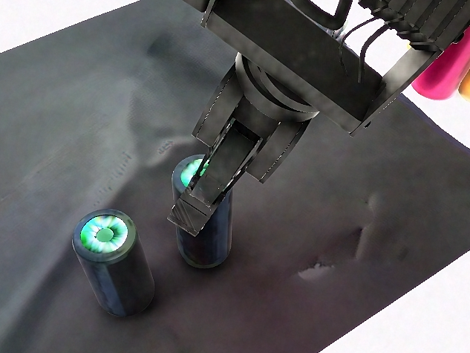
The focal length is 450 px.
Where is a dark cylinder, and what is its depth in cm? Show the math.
Position in the image: (117, 278)
Opposite edges: (86, 274), (143, 251)
Size in pixels = sqrt((143 - 86)**2 + (274 - 251)**2) = 61 px
Physical size ~ 4.9 cm
Depth = focal length * physical size / size in pixels = 450 * 4.9 / 61 = 36.1 cm
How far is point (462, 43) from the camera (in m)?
0.559
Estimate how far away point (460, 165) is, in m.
0.577
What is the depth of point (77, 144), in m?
0.530
